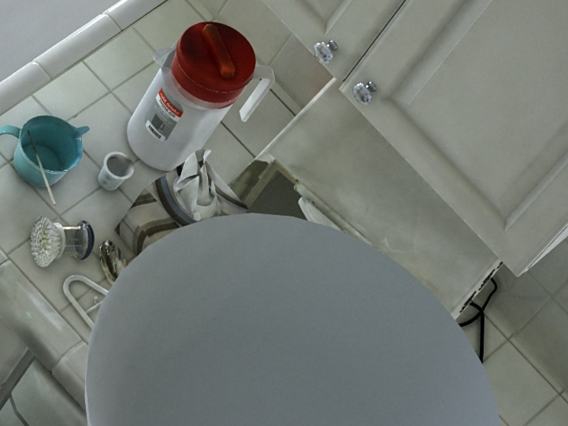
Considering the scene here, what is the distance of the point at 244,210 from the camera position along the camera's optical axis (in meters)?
4.482

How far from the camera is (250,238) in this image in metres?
2.516

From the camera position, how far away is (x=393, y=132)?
417.9 centimetres

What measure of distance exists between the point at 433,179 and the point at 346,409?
1653 mm

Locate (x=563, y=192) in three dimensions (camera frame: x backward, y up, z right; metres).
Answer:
(-4.022, 0.026, 0.359)

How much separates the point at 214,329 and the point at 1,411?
83.58 inches

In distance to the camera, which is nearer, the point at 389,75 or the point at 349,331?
the point at 349,331

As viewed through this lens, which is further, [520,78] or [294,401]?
[520,78]

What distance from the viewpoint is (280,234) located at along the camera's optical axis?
2.521m

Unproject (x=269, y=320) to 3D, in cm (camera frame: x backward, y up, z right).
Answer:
(-254.0, -8.7, -1.2)

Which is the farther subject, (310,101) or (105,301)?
(310,101)

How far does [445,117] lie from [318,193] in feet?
1.345

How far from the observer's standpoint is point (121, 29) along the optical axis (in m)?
4.727

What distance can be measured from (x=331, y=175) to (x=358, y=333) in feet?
6.373

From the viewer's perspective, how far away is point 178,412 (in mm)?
2482

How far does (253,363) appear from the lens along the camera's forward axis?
99.59 inches

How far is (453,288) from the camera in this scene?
4.466m
